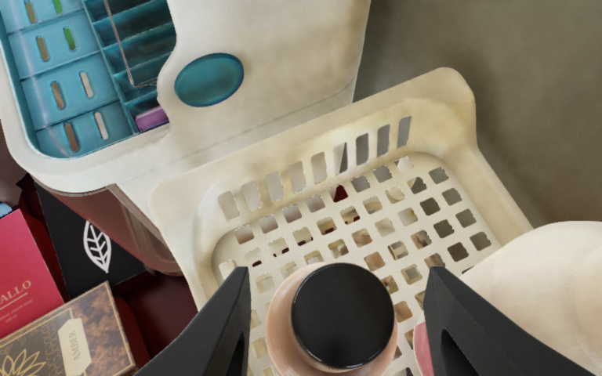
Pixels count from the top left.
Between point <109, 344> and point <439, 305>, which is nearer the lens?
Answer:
Point <439, 305> is in front.
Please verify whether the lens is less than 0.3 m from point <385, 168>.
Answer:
Nope
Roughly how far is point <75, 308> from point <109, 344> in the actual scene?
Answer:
0.071 m or so.
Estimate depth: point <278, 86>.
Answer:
0.289 m or so.
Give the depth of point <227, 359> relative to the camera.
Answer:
Looks like 0.083 m.
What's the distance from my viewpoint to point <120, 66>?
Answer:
Roughly 0.324 m.
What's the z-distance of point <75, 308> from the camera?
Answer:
0.475 m from the camera.
